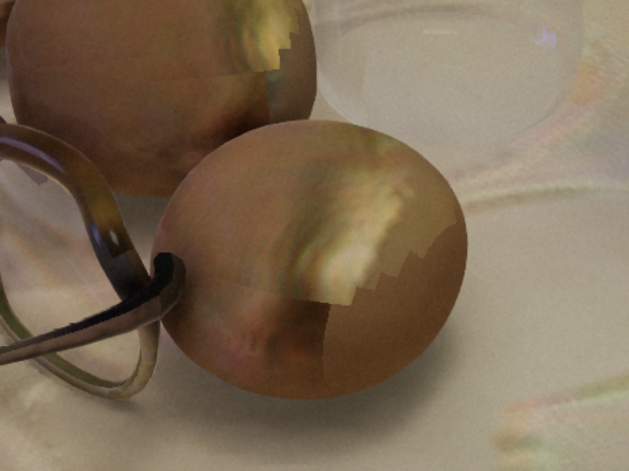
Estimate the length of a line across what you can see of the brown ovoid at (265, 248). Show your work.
Real size ~ 5.4 cm
Endpoints: (159, 222), (457, 297)
Size in the image = sqrt((457 - 159)**2 + (297 - 222)**2) = 307 px
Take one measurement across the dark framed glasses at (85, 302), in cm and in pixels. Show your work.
Real size ~ 4.3 cm
Endpoints: (85, 157), (85, 393)
Size in the image = 393 - 157 = 236 px
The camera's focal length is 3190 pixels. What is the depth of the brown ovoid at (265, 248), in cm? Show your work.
Distance from the camera = focal length * real size / size in the image = 3190 * 5.4 / 307 = 56.1 cm
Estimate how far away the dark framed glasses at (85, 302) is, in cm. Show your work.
Distance from the camera = focal length * real size / size in the image = 3190 * 4.3 / 236 = 58.1 cm
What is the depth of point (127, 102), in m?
0.587
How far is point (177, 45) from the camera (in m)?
0.589
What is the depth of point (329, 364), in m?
0.543
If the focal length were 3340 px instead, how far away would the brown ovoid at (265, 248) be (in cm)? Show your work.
Distance from the camera = focal length * real size / size in the image = 3340 * 5.4 / 307 = 58.7 cm
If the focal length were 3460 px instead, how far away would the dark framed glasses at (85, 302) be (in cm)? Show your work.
Distance from the camera = focal length * real size / size in the image = 3460 * 4.3 / 236 = 63.0 cm
